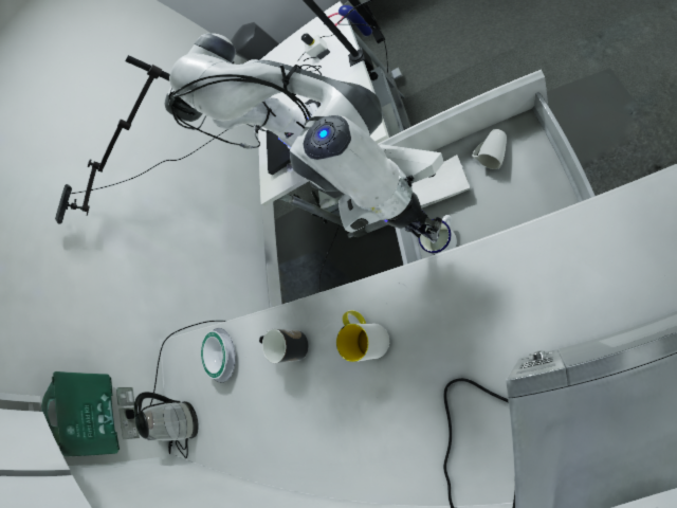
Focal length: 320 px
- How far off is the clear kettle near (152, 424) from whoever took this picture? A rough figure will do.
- 38 in
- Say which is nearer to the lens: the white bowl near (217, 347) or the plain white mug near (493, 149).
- The plain white mug
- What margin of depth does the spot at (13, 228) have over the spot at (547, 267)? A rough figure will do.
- 14 in
